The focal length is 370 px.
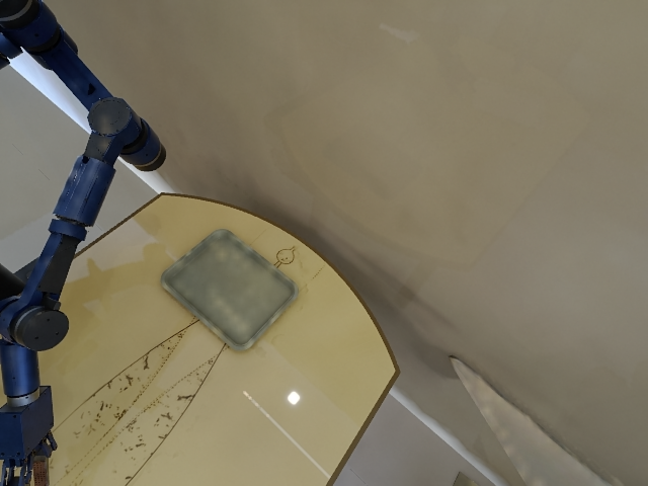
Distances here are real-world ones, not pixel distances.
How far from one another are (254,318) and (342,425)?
32.6 cm

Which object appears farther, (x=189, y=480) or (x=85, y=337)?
(x=85, y=337)

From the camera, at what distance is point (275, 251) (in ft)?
3.462

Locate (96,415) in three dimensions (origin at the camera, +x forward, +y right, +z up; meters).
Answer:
(0.789, -0.481, -0.365)

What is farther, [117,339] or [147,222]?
[147,222]

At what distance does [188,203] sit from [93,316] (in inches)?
15.45

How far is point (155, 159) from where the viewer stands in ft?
2.454

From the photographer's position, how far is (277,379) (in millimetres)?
874

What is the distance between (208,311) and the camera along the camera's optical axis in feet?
3.074

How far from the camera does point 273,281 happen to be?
3.289 ft

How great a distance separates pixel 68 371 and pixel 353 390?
64.3 centimetres

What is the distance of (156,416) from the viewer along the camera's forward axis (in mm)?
802

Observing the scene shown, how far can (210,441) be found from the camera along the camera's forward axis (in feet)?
2.592

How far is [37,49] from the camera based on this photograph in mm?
713

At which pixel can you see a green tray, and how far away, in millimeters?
[258, 288], 988 millimeters

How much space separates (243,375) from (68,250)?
459mm

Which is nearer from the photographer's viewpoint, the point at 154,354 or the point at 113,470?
the point at 113,470

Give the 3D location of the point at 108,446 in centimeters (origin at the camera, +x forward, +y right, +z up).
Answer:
(76.4, -44.0, -41.6)
